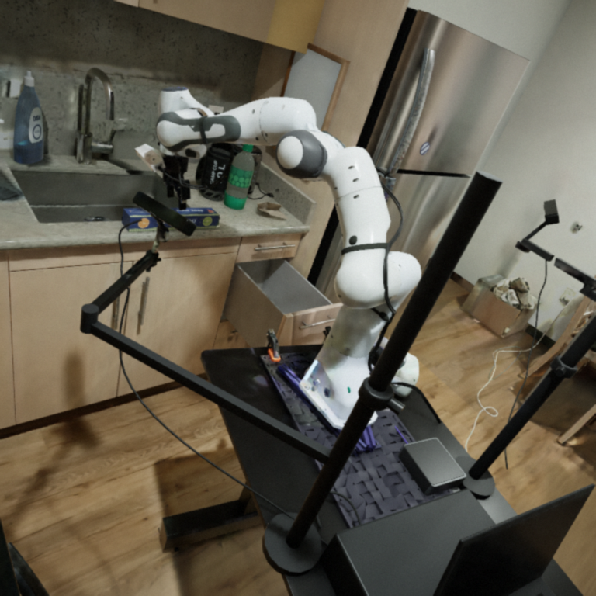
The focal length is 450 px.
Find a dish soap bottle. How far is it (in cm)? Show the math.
Position in the image: (29, 102)
Endpoints: (28, 70), (28, 163)
Span in pixels = 163 - 70 = 93 px
Actual span ~ 29.3 cm
Depth = focal length * actual span / span in pixels = 450 * 29.3 / 93 = 141.8 cm
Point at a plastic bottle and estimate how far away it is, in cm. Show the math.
Position in the image: (235, 201)
Endpoints: (232, 208), (246, 151)
Span in pixels = sqrt((246 - 232)**2 + (208 - 151)**2) = 59 px
Actual span ~ 22.2 cm
Depth = focal length * actual span / span in pixels = 450 * 22.2 / 59 = 169.3 cm
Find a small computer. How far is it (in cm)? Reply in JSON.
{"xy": [430, 474], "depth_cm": 102.0}
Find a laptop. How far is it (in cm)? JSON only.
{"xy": [538, 531], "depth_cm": 70.3}
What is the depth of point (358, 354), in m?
1.068
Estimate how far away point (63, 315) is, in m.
1.430
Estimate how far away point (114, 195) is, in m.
1.797
